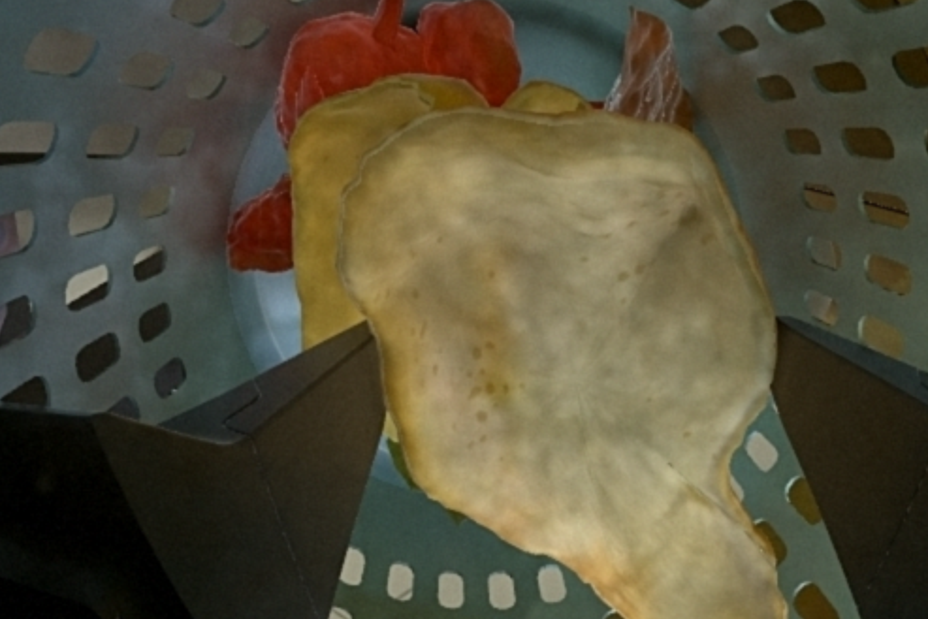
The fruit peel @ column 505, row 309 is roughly 73 mm across.
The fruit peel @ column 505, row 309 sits 108 mm from the camera.
